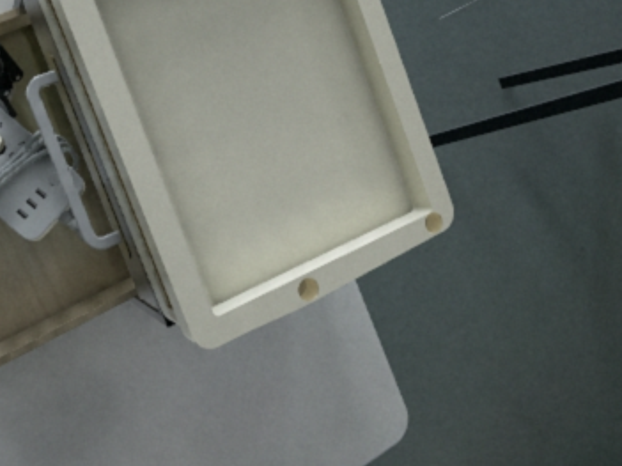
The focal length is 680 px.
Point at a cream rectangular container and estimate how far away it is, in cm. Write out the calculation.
Pixel: (234, 61)
Edge pixels: (97, 148), (394, 42)
Apparent span = √((394 − 97)² + (148 − 42)²) = 315 px
Actual span ≈ 27.9 cm
Distance from the camera = focal length × actual span ÷ apparent span = 680 × 27.9 ÷ 315 = 60.2 cm
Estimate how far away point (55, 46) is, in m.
0.600
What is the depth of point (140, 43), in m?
0.548
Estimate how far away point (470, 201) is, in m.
1.934
